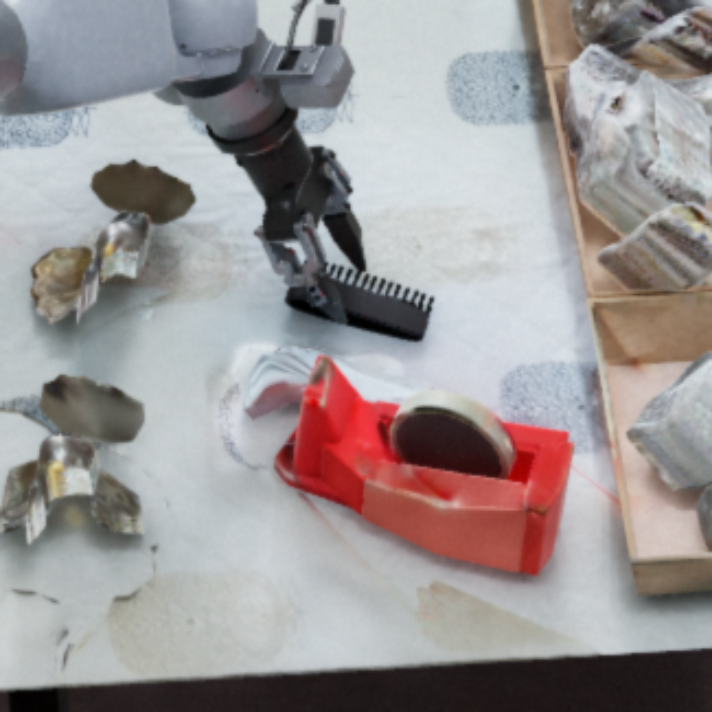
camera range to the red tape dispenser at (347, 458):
222 cm
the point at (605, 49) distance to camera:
251 cm
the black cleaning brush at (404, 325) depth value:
236 cm
